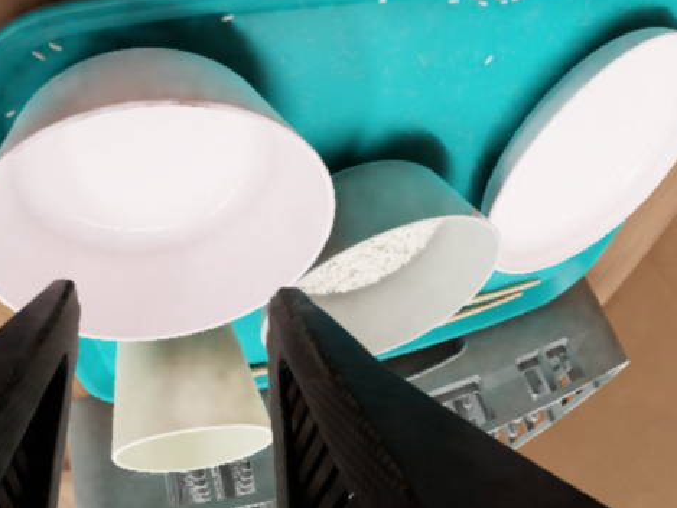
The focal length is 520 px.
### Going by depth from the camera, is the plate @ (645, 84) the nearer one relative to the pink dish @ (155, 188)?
no

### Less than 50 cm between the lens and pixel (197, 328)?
yes

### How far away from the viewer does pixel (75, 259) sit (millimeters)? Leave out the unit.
190

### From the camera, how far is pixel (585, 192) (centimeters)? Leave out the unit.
34.0

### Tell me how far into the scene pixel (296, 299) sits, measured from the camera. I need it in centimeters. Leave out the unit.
9.6

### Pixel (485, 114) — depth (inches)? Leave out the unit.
9.4

